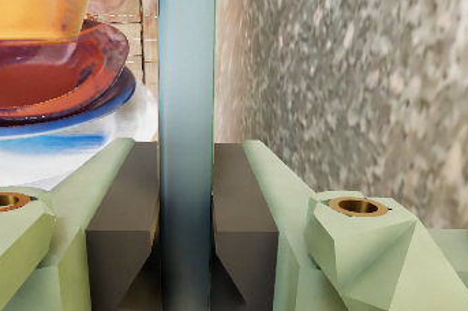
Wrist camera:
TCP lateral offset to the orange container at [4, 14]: 0.140 m to the left
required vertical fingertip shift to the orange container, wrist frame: 0.047 m up
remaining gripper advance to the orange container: 0.289 m
